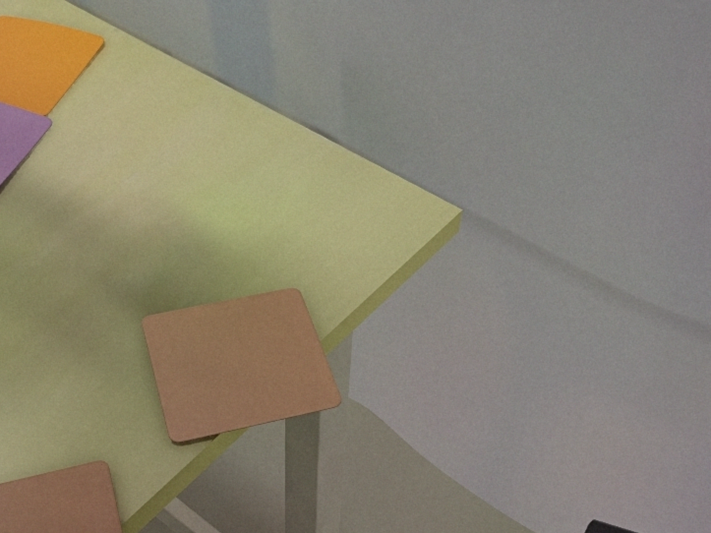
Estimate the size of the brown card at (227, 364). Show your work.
True size ≈ 9.9 cm
Edges: (155, 381), (320, 344)
Apparent size = √((320 − 155)² + (381 − 344)²) = 169 px
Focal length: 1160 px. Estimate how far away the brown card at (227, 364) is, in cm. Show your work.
Distance from the camera = focal length × true size ÷ apparent size = 1160 × 9.9 ÷ 169 = 68.0 cm
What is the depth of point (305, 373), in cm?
66.8
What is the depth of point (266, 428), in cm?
154.3
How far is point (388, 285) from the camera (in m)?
0.727
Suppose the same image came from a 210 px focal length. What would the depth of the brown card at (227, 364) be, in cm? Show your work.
Distance from the camera = focal length × true size ÷ apparent size = 210 × 9.9 ÷ 169 = 12.3 cm
